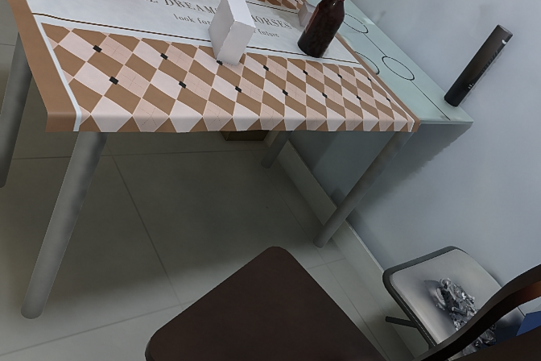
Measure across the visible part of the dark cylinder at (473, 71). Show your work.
True size ≈ 26.9 cm
Endpoints: (449, 104), (506, 28)
Apparent size = √((506 − 449)² + (104 − 28)²) = 95 px
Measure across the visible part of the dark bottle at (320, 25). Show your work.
True size ≈ 7.5 cm
Endpoints: (309, 19), (335, 33)
Apparent size = √((335 − 309)² + (33 − 19)²) = 30 px
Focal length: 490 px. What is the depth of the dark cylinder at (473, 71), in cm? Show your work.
Distance = focal length × true size / apparent size = 490 × 26.9 / 95 = 138.7 cm
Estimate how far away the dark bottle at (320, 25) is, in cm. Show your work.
Distance = focal length × true size / apparent size = 490 × 7.5 / 30 = 122.5 cm
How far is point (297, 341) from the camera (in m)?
0.990
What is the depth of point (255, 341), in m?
0.939
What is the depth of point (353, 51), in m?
1.447
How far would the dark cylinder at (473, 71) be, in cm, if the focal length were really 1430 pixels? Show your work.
Distance = focal length × true size / apparent size = 1430 × 26.9 / 95 = 404.9 cm
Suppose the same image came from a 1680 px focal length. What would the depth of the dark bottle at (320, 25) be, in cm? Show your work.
Distance = focal length × true size / apparent size = 1680 × 7.5 / 30 = 420.0 cm
